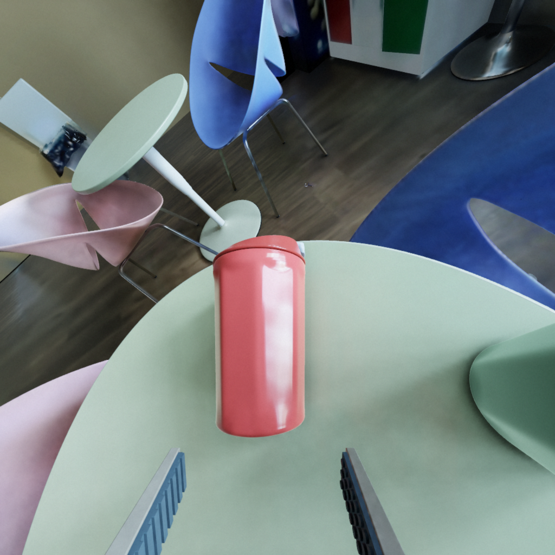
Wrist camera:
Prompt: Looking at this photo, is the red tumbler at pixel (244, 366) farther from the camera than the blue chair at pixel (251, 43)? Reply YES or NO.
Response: NO

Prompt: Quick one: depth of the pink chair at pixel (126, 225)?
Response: 74.5 centimeters

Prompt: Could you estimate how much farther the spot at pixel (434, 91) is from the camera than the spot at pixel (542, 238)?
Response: 41.4 centimeters

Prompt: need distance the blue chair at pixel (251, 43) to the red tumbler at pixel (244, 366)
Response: 142.0 centimeters

